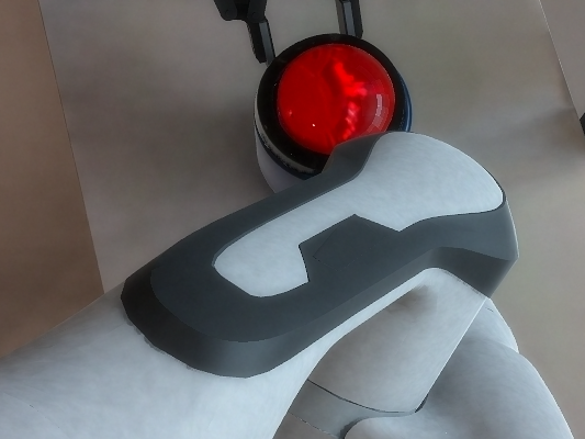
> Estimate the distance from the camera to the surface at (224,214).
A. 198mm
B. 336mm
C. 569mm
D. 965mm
D
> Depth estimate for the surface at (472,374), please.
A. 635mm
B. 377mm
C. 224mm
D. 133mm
A
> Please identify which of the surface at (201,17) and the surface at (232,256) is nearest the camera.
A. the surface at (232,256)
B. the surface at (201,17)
A
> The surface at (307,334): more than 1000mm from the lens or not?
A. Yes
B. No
B
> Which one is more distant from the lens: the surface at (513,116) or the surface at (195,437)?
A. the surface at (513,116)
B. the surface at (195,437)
A
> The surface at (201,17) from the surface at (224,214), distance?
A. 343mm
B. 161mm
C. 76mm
B
